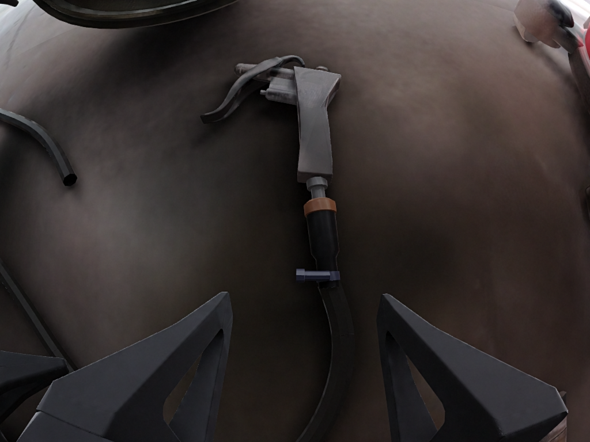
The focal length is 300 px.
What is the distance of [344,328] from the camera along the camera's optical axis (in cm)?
17.2

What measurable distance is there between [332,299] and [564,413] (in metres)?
0.148

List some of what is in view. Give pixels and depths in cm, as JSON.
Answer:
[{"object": "air blow gun", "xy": [305, 84], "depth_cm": 21.5}, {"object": "black air hose", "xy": [340, 346], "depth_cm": 17.0}]

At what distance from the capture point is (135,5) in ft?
0.641

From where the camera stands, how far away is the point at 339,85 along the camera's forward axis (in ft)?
0.752

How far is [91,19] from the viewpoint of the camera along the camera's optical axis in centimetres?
18.1

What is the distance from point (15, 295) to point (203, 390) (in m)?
0.236

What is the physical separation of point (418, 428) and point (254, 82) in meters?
0.256

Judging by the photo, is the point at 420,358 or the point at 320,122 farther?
the point at 320,122

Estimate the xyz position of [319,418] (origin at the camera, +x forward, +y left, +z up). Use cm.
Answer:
(15.7, -1.5, -12.1)

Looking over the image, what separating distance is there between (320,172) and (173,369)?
0.156 meters

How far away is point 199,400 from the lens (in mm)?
84

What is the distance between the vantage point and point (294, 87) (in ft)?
0.721

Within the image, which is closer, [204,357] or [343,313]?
[204,357]

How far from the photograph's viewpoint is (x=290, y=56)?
23.1 cm

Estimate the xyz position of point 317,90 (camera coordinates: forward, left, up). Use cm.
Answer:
(21.4, -1.7, 10.0)

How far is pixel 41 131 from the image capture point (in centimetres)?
22.4
